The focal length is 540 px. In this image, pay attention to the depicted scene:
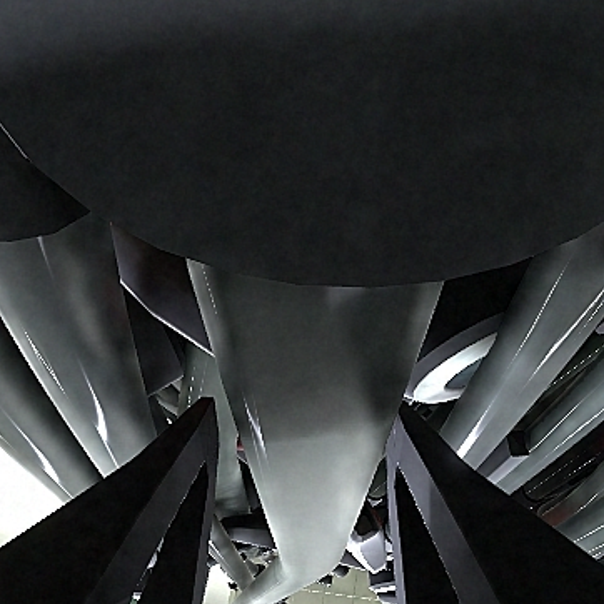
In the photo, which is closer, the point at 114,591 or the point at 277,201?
the point at 277,201

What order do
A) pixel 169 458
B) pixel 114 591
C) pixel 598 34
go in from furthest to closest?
pixel 169 458 > pixel 114 591 > pixel 598 34

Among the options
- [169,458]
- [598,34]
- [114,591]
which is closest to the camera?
[598,34]

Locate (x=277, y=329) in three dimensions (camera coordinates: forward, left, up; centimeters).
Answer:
(5.7, 0.3, -0.3)

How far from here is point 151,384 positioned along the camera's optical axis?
17.9 cm

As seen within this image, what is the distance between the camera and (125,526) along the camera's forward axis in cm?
6.2

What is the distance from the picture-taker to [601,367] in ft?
0.477

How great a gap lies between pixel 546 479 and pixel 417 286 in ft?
1.123

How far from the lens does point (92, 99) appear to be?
23 millimetres

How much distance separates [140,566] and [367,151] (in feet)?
0.208

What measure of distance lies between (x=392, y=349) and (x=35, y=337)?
0.044 metres

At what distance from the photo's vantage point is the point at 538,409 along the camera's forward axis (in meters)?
0.303

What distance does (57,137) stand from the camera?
0.97 inches

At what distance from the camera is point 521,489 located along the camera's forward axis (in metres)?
0.358

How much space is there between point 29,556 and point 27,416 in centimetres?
5.4

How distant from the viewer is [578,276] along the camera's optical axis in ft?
0.277

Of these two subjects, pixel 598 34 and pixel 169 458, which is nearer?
pixel 598 34

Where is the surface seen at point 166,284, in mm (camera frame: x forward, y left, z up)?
(108, 28, 4)

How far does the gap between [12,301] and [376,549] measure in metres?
0.283

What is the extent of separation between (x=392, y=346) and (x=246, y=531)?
1.087 feet

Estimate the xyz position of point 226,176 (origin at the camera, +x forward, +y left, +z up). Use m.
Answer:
(0.027, 0.004, 0.007)

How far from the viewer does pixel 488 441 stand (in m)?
0.145

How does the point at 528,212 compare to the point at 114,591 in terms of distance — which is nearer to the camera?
the point at 528,212
